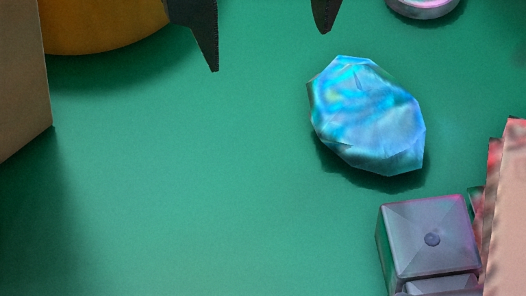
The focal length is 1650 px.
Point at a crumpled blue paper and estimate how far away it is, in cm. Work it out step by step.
Pixel: (348, 89)
Edge pixels: (322, 71), (415, 169)
Size in pixels = √((415 − 322)² + (169 − 71)²) = 135 px
Physical size ≈ 5.2 cm
Depth = focal length × physical size / size in pixels = 1650 × 5.2 / 135 = 63.6 cm
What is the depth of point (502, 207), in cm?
59.5
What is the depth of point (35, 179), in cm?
62.1
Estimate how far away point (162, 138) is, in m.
0.633
